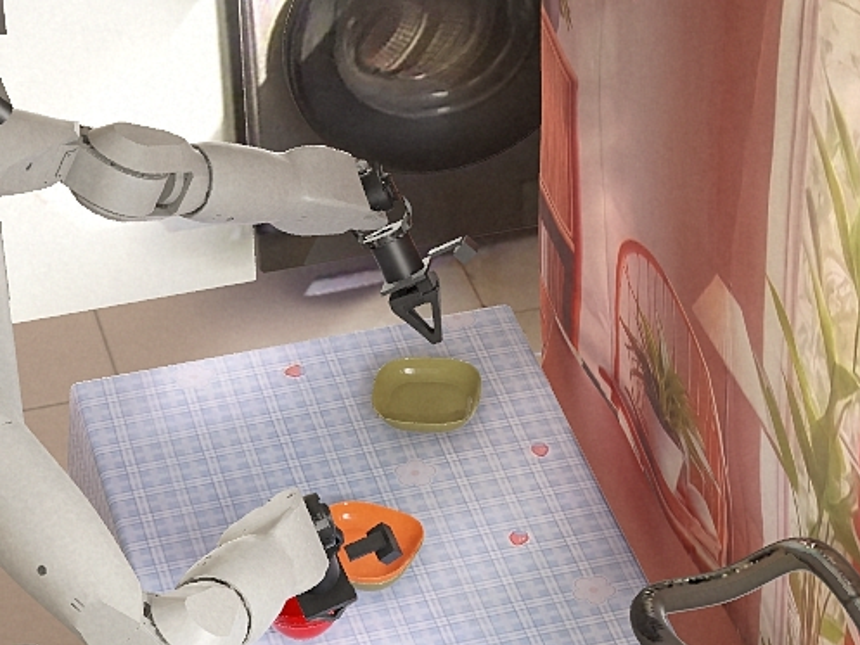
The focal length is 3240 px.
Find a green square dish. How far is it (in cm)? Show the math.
Position in the image: (442, 391)
Edge pixels: (372, 394), (480, 394)
Size in pixels = 480 − 372 = 108 px
Physical size ≈ 14.6 cm
Depth = focal length × physical size / size in pixels = 3240 × 14.6 / 108 = 438.0 cm
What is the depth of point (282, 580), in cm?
352.7
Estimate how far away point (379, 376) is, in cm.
439.1
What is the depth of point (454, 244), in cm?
436.0
